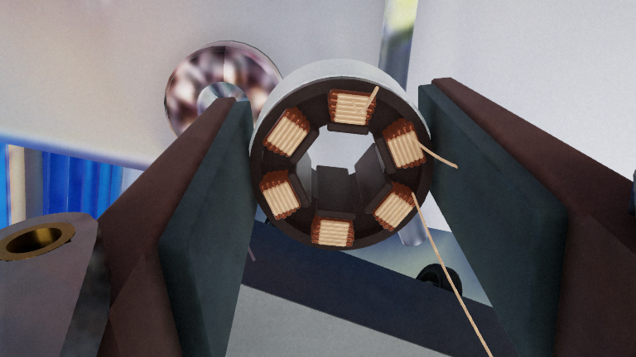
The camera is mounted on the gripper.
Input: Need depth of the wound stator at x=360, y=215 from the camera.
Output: 10.2 centimeters.
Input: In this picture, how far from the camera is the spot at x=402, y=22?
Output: 14.5 centimeters.
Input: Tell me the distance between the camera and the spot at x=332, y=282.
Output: 79.7 centimeters.
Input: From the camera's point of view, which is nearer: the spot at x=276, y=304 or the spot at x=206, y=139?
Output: The spot at x=206, y=139.
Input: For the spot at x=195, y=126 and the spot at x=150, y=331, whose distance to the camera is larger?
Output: The spot at x=195, y=126.
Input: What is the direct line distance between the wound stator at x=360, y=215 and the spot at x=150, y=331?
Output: 6.1 centimeters.
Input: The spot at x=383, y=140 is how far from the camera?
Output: 9.2 centimeters.
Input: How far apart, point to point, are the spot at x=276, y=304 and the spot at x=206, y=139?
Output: 66.1 centimeters.
